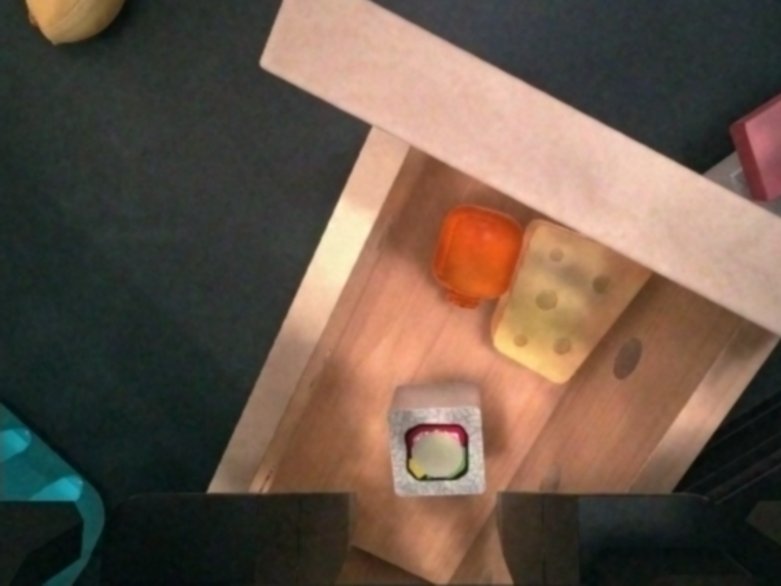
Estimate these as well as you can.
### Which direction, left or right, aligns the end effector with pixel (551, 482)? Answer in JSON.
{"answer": "right"}

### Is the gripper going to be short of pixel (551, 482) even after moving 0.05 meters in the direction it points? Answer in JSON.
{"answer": false}

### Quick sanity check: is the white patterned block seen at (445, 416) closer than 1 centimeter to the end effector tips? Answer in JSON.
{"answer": false}

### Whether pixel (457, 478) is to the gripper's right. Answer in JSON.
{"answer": true}

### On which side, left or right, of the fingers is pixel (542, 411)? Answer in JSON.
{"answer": "right"}

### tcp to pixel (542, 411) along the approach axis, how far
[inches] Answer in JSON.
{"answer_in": 1.6}

